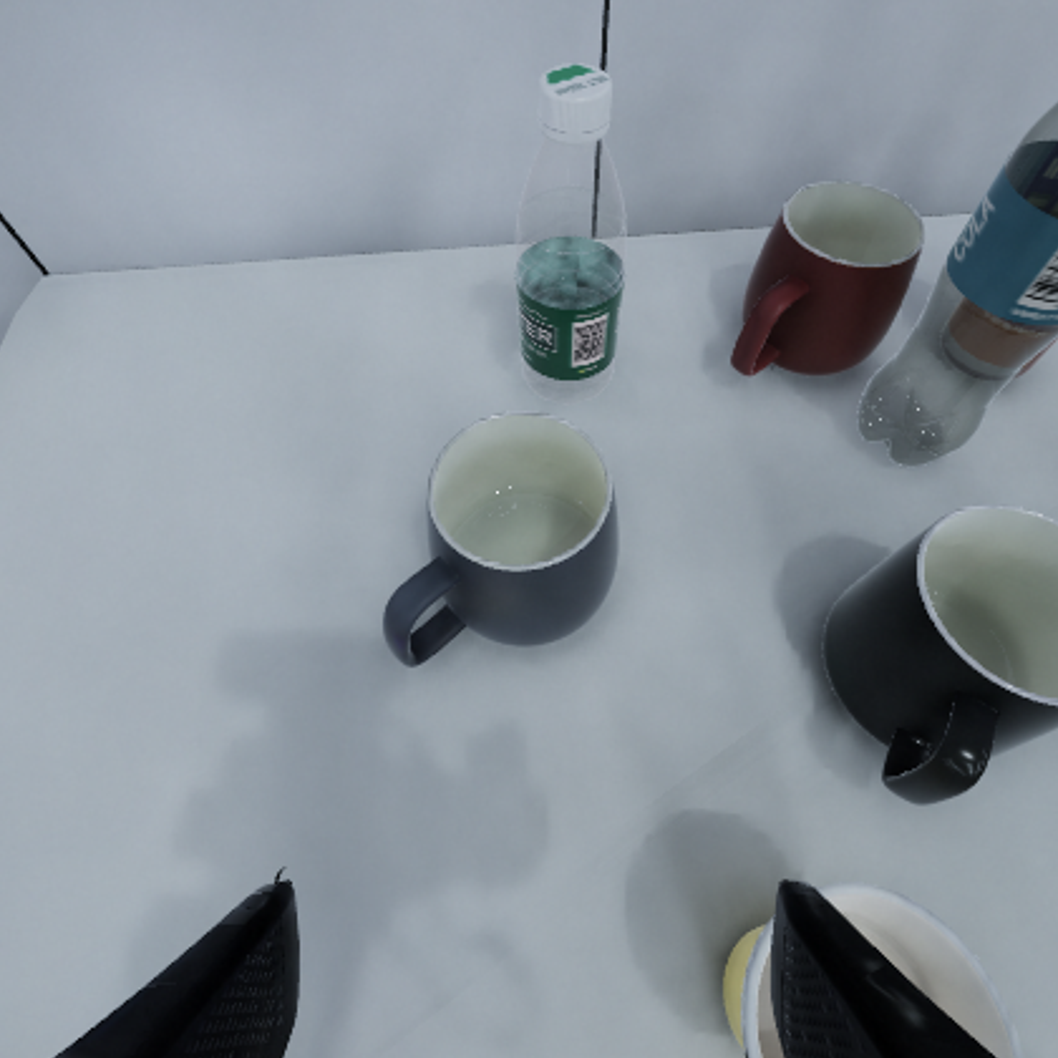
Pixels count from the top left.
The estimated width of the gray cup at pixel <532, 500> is 9 centimeters.
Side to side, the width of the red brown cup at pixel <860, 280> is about 9 centimeters.
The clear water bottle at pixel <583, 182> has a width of 5 centimeters.
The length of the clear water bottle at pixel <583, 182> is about 17 centimeters.
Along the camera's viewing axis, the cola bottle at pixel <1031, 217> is 25 centimeters out.
